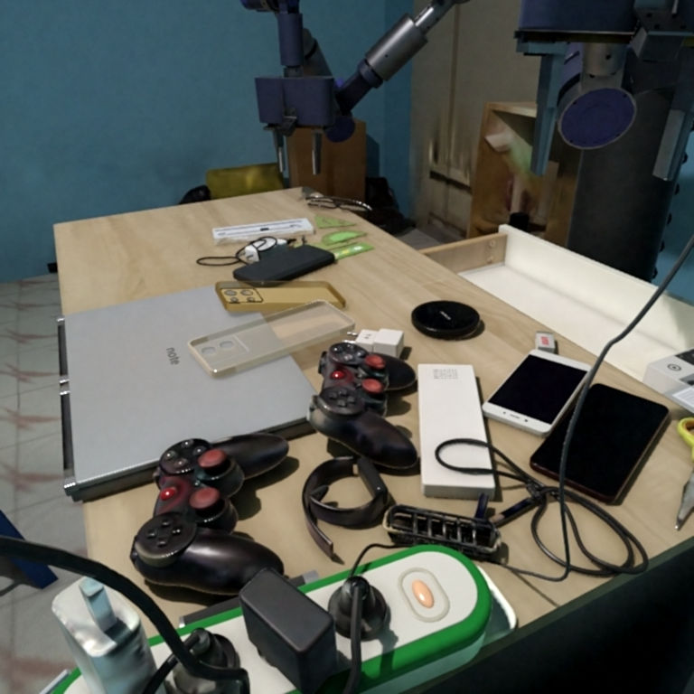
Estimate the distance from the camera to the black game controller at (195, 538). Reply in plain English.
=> That's 0.398 m.
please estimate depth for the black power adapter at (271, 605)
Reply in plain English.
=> Roughly 0.306 m from the viewpoint.
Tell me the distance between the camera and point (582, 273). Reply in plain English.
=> Roughly 0.962 m.
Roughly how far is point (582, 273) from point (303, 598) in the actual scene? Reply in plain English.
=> Close to 0.820 m.
